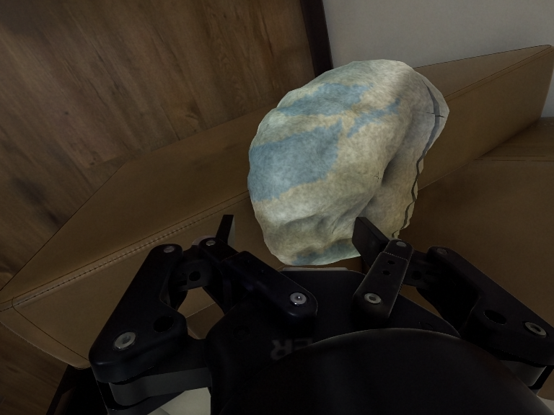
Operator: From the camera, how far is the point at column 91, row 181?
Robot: ~75.6 centimeters.
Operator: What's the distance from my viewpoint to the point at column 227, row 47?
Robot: ~75.8 centimeters.
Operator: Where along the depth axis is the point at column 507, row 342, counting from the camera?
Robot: ~7.2 centimeters.
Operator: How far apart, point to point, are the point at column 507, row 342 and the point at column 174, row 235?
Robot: ~21.0 centimeters.
